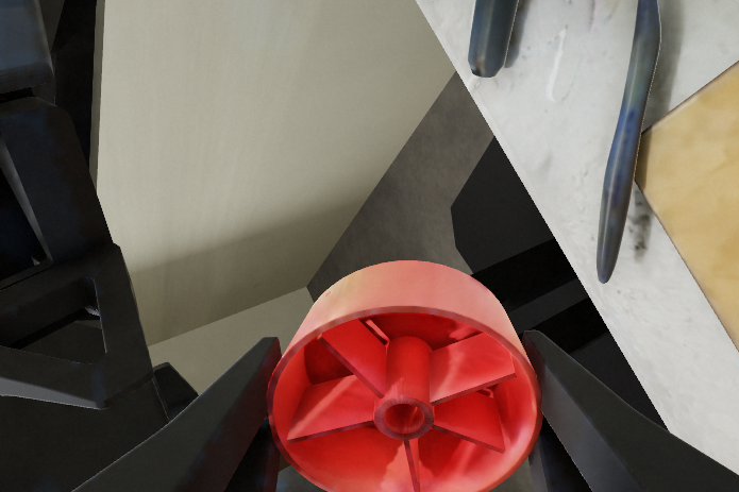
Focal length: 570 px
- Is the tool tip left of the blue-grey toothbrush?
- yes
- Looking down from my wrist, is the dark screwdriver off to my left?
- no
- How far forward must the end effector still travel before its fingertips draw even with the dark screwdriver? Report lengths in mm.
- 210 millimetres
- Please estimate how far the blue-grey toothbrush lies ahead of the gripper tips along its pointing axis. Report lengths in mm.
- 141 millimetres
